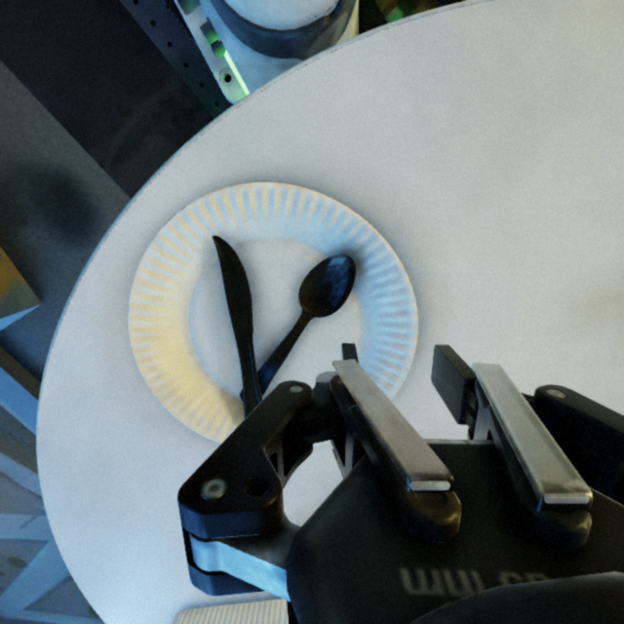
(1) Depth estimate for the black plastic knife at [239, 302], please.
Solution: 9.6 in
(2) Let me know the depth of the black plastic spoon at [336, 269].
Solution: 9.4 in
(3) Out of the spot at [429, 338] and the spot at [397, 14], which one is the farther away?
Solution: The spot at [397, 14]
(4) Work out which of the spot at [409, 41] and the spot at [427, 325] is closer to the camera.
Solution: The spot at [409, 41]
